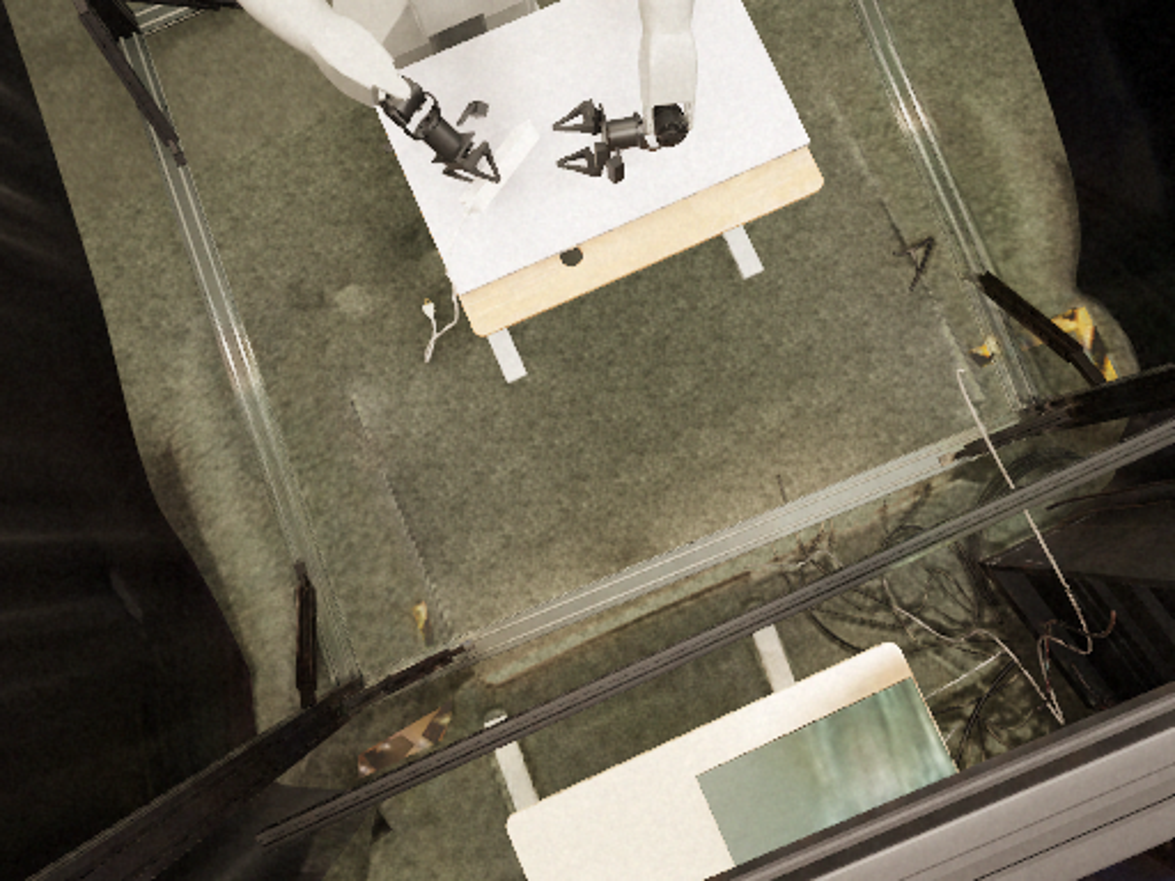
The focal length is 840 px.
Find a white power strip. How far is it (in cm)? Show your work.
Pixel: (508, 147)
Opposite edges: (465, 213), (532, 126)
Size in the image = √((532 - 465)² + (213 - 126)²) = 110 px
Physical size ≈ 21.2 cm
Depth = focal length × physical size / size in the image = 840 × 21.2 / 110 = 161.9 cm
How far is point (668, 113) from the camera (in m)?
1.566
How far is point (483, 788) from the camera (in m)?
2.248
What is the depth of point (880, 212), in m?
2.404
